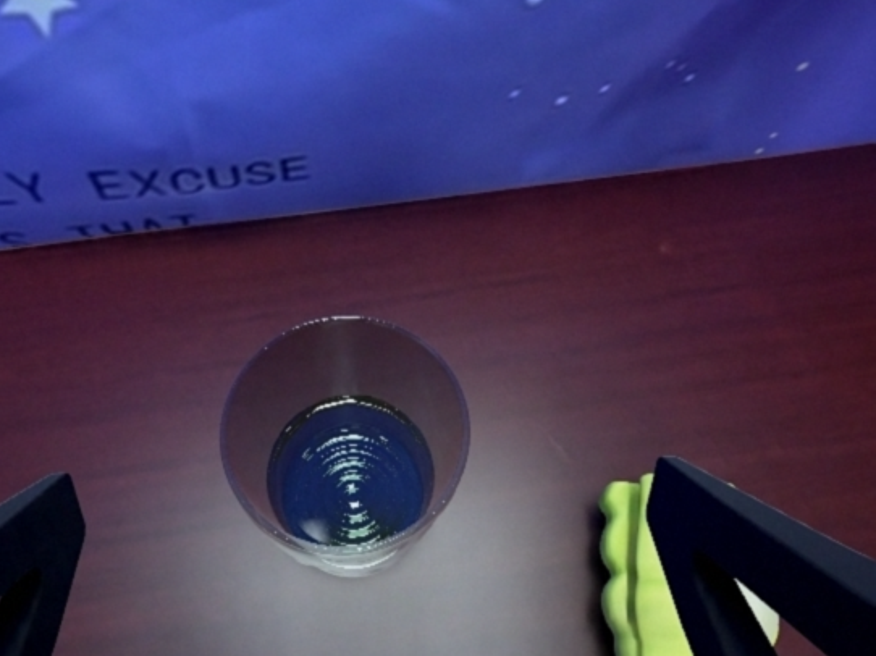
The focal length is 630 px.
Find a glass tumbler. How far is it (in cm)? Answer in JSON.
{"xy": [341, 391], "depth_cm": 26.0}
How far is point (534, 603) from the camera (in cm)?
25.0
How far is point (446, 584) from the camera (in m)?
0.255
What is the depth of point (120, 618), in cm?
25.1
